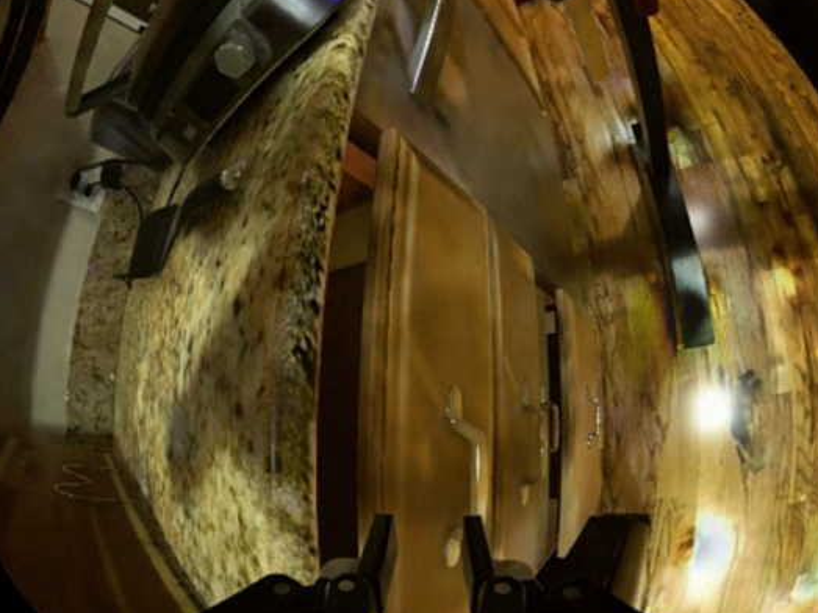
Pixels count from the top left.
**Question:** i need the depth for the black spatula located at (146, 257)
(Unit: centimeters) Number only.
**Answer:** 34.6

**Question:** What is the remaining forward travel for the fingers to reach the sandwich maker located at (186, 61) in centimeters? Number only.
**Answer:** 9.9

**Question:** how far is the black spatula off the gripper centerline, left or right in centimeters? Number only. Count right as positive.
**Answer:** -36.3

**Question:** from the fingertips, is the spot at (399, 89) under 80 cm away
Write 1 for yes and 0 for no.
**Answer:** 1

